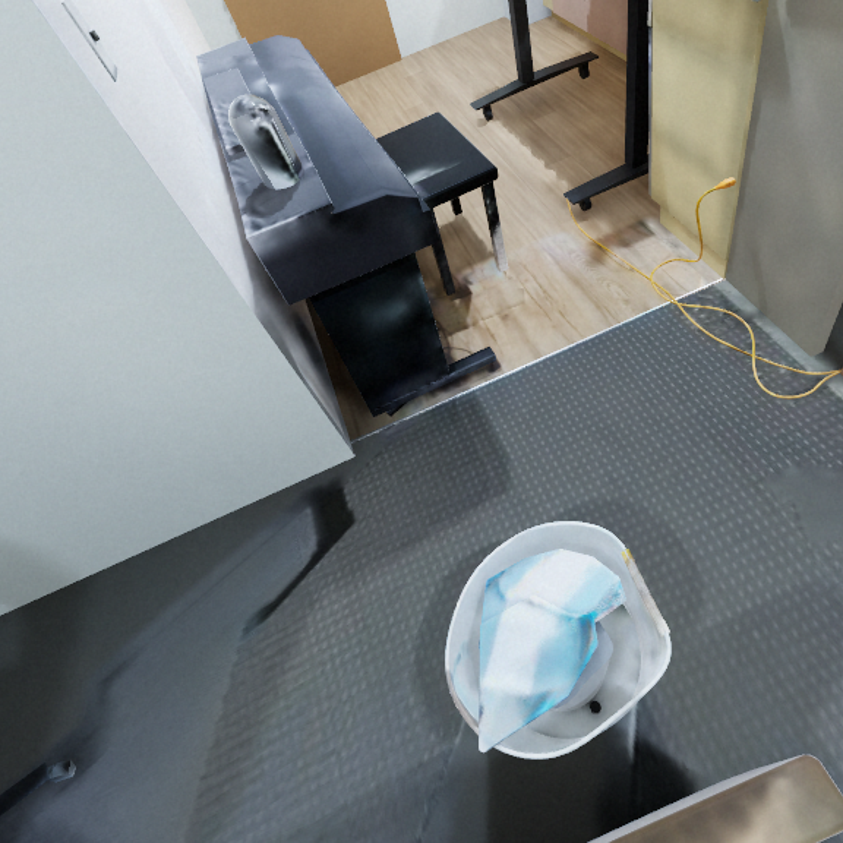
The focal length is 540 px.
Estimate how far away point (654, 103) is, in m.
1.77
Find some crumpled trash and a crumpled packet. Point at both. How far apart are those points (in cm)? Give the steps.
Crumpled trash: at (530, 575), depth ≈ 111.2 cm
Crumpled packet: at (536, 654), depth ≈ 99.6 cm
Offset across the image ≈ 11.2 cm
Depth offset = 111.2 - 99.6 = 11.6 cm
Straight-line distance = √(offset across the image² + depth offset²) = √(11.2² + 11.6²) = 16.1 cm
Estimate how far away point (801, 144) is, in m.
1.30
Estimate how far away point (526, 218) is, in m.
2.30
